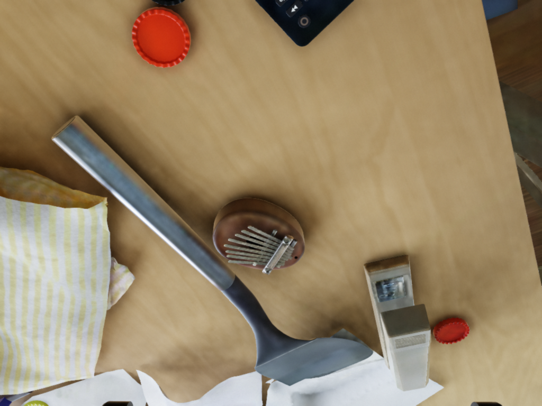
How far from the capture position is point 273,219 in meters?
0.314

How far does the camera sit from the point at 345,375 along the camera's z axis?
0.457 metres

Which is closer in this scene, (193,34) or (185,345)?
(193,34)

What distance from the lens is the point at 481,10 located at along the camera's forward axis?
253 millimetres

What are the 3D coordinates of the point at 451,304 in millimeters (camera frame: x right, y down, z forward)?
(162, 91, 400)

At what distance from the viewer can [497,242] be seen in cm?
35.8

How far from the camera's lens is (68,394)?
446mm

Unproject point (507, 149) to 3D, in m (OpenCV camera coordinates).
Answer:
(0.163, -0.037, 0.307)

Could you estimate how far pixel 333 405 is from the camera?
0.466m

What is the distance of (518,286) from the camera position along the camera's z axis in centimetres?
38.9

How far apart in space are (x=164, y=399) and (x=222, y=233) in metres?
0.215

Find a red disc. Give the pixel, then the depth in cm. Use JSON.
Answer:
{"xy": [154, 33], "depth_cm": 24.9}

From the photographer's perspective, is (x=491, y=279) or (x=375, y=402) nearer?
(x=491, y=279)

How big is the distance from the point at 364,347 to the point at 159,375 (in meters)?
0.205

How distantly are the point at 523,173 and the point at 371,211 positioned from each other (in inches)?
10.52

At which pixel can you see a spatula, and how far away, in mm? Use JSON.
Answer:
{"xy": [137, 196], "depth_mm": 293}

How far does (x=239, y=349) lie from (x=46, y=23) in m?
0.314

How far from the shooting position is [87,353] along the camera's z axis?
1.219 feet

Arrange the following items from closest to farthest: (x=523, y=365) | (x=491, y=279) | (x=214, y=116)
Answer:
1. (x=214, y=116)
2. (x=491, y=279)
3. (x=523, y=365)
